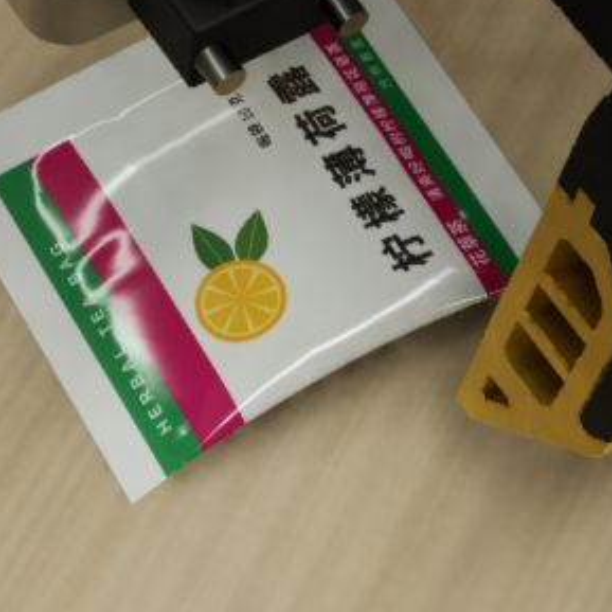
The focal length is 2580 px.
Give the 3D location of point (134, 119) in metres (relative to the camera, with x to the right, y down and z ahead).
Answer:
(-0.028, -0.030, 0.418)

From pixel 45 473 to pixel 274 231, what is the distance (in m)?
0.052

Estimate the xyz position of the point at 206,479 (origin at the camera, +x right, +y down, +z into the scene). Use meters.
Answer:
(-0.015, 0.027, 0.395)

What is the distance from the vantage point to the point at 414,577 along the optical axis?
0.389m

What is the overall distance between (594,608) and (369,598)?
0.110 ft

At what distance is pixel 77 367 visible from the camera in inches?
15.77

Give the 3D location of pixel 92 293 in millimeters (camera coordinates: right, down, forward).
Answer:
(-34, -2, 405)

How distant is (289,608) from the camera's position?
0.386m

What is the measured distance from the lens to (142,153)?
0.413m

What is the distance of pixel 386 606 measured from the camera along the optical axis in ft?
1.268

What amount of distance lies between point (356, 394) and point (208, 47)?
121 mm

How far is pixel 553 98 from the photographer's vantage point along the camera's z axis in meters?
0.425

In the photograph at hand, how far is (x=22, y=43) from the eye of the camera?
0.428 metres

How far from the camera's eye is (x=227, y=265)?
402 millimetres

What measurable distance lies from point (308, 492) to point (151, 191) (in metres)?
0.055

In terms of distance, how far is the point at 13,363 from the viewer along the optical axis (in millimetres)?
403
